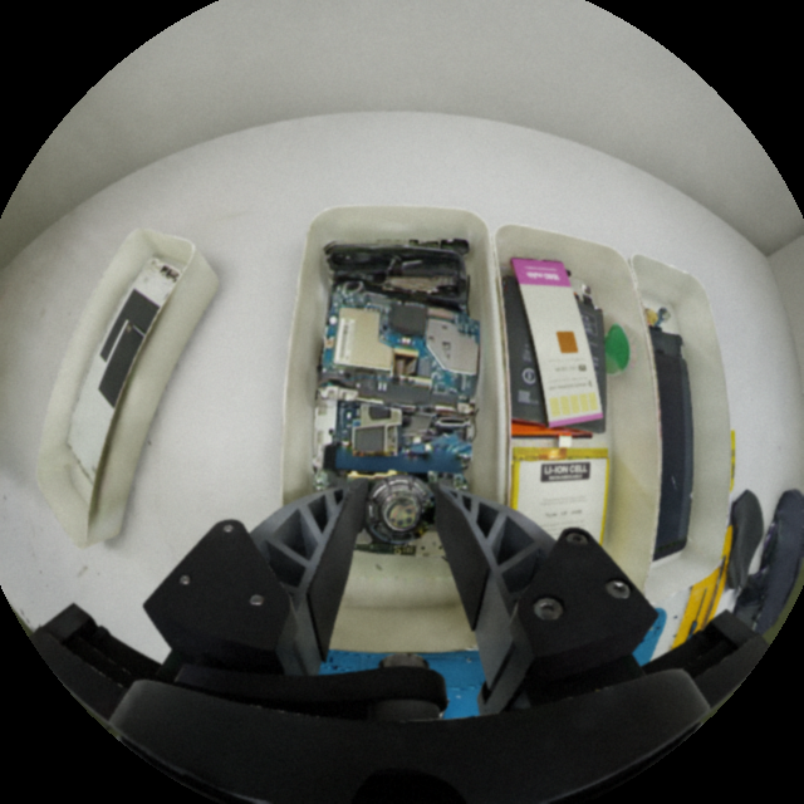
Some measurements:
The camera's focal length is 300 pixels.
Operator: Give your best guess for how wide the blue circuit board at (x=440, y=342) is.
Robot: 2.0 in.
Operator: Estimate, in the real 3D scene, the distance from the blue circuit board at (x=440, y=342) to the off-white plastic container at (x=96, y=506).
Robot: 8.7 in.
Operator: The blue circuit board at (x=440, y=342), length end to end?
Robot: 2.8 in.
